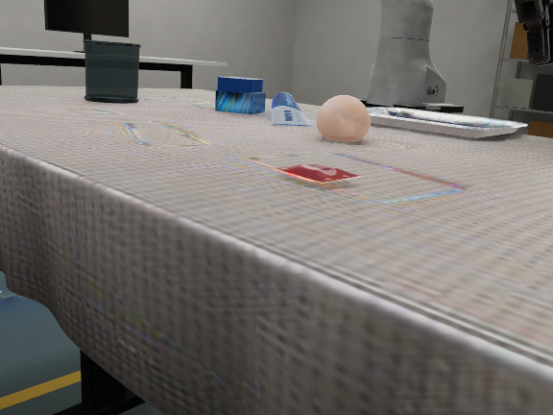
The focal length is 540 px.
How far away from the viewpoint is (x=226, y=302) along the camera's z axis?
0.275 meters

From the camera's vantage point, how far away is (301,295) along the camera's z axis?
23.2 cm

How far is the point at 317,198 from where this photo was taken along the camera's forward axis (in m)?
0.351

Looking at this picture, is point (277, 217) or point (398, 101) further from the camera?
point (398, 101)

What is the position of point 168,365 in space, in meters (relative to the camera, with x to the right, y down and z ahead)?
(-0.064, 0.094, 0.326)

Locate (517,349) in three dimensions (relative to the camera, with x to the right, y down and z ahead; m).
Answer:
(0.077, 0.045, 0.172)

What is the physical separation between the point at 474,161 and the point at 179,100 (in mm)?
628

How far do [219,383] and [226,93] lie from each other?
61.2 centimetres

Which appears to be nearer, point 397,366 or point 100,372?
point 397,366

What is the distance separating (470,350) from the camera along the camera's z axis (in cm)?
17.8

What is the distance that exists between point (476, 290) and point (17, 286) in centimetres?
41.3

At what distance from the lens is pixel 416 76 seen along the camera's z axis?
1.133 meters

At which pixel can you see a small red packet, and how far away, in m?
(307,171), 0.390 m

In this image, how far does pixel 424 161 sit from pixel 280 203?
23.6cm

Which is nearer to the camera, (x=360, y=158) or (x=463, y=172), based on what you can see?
(x=463, y=172)

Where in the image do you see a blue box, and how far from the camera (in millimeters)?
[234, 98], 842 millimeters

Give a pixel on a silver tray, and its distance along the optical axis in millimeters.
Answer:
(468, 124), 887 millimeters

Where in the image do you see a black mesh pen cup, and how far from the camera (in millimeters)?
[107, 86], 860 millimeters

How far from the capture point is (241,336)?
273 millimetres

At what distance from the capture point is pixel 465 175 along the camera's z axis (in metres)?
0.463

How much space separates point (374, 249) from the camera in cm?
25.9
